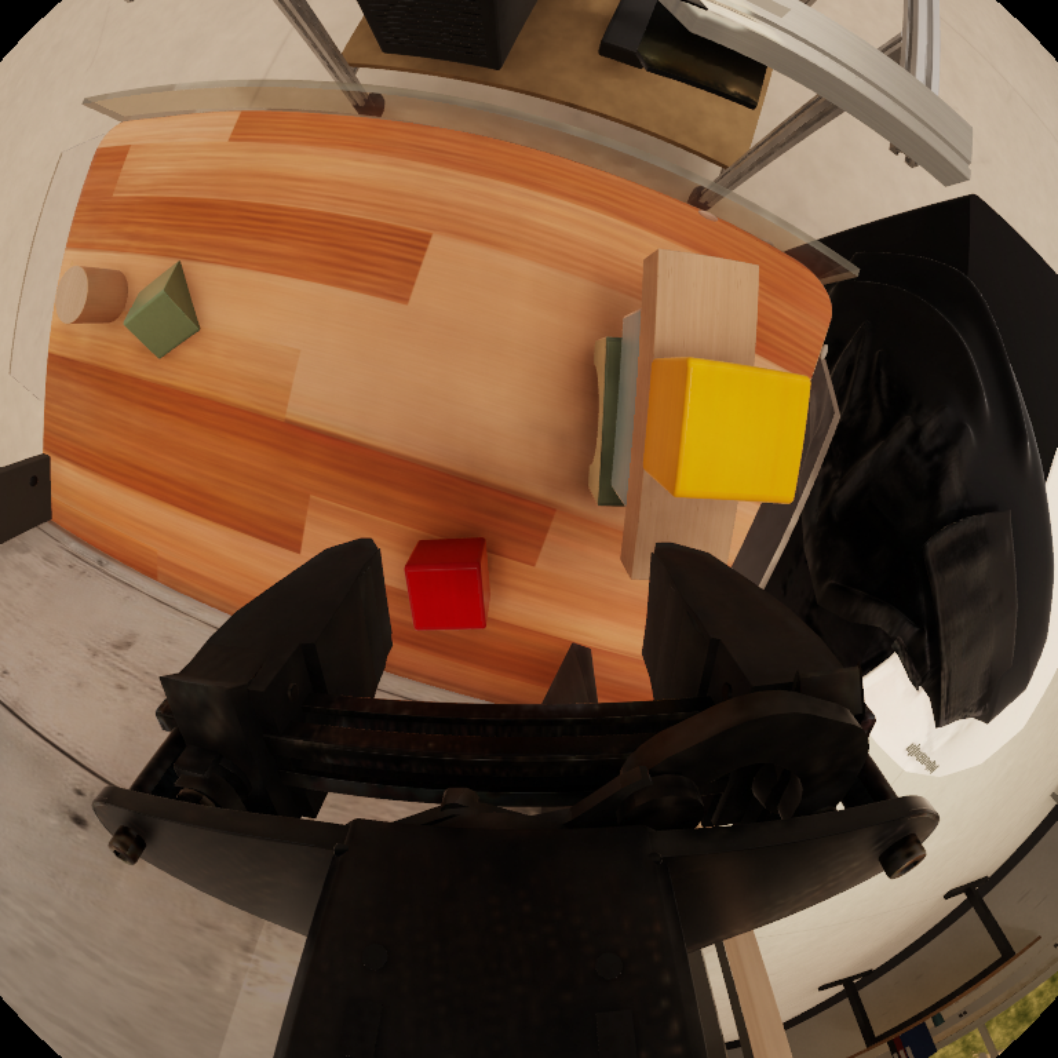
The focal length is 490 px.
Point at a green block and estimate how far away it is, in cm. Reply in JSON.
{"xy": [608, 368], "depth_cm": 15.7}
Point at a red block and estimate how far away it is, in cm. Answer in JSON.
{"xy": [456, 573], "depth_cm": 18.1}
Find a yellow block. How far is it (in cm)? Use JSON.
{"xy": [710, 453], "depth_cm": 9.4}
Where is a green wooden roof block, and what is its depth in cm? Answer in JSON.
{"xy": [168, 324], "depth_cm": 16.3}
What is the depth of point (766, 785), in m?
0.049
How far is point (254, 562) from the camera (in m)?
0.211
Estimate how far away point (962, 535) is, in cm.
21.5
